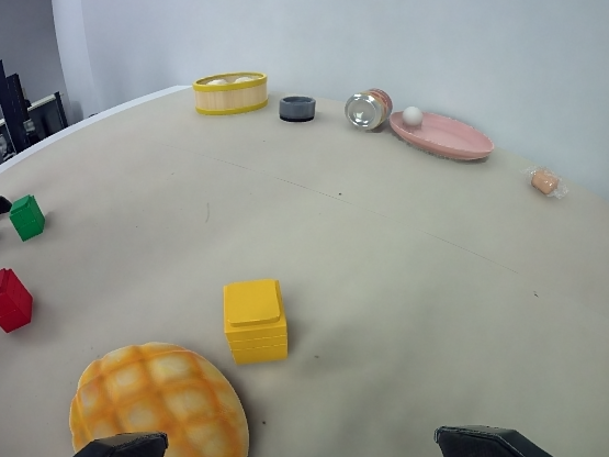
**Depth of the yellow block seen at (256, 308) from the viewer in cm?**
Maybe 14.6 cm.

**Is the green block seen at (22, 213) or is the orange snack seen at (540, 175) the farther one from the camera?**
The farther one is the orange snack.

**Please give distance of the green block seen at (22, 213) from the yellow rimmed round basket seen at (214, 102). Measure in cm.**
It comes to 41.1 cm.

